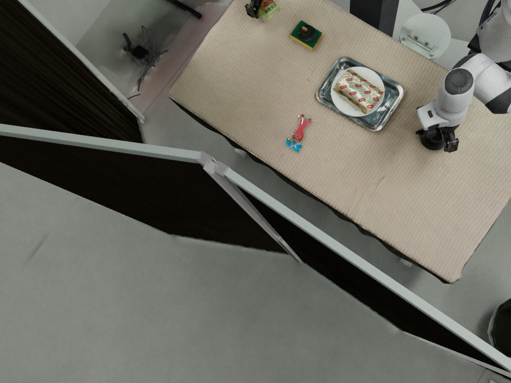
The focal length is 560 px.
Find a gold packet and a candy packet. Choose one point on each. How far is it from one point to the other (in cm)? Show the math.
Gold packet: at (366, 99), depth ≈ 189.5 cm
Candy packet: at (304, 125), depth ≈ 192.8 cm
Difference across the image ≈ 22.9 cm
Depth difference = 192.8 - 189.5 = 3.3 cm
Distance = √(difference across the image² + depth difference²) = √(22.9² + 3.3²) = 23.1 cm
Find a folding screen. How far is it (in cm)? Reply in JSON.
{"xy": [159, 187], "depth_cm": 128.0}
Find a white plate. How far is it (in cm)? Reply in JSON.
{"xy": [351, 110], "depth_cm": 192.2}
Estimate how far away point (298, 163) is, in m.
1.919
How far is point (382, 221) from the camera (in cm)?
185.1
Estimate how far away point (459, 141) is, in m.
1.873
